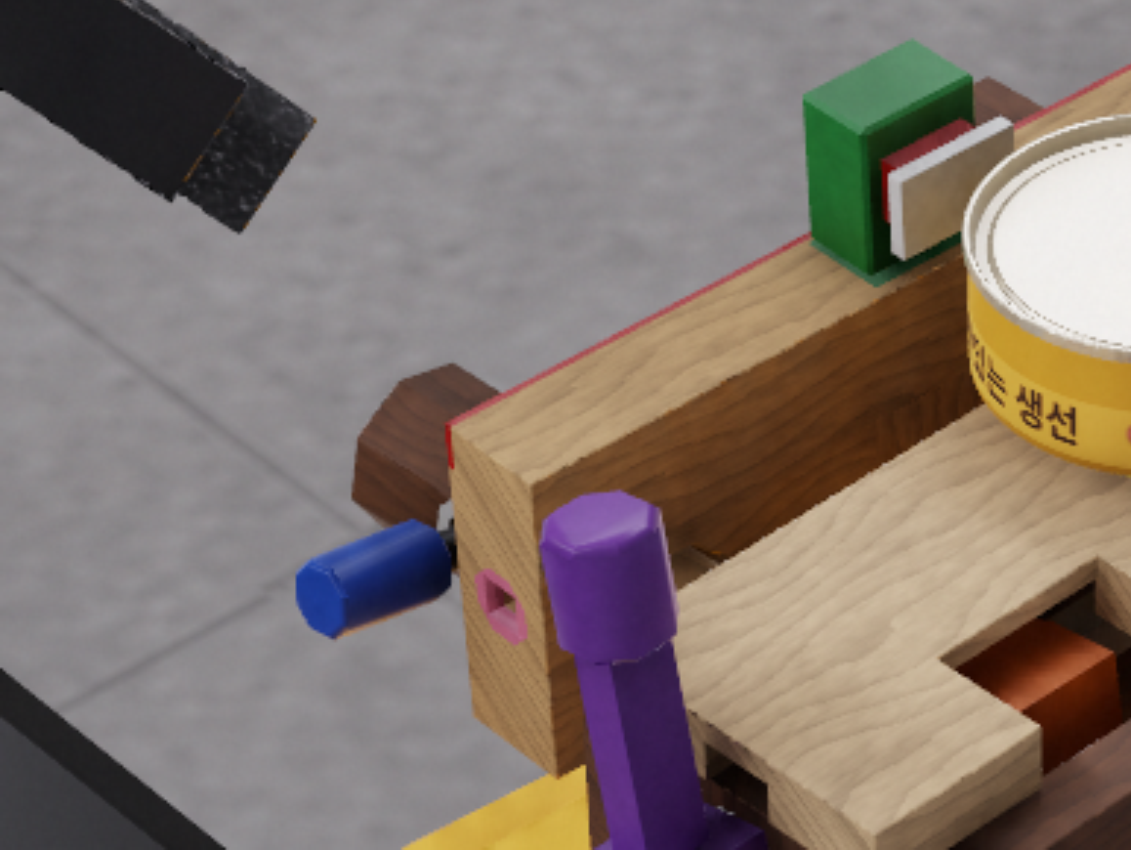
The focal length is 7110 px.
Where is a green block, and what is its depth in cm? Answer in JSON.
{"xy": [877, 212], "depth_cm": 133.2}
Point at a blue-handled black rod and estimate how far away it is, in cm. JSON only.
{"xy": [364, 599], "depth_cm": 132.2}
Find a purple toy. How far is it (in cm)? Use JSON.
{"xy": [643, 795], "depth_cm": 121.0}
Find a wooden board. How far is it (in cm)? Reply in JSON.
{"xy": [921, 587], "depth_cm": 125.3}
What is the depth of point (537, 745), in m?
1.33
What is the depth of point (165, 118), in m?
1.33
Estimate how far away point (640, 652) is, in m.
1.19
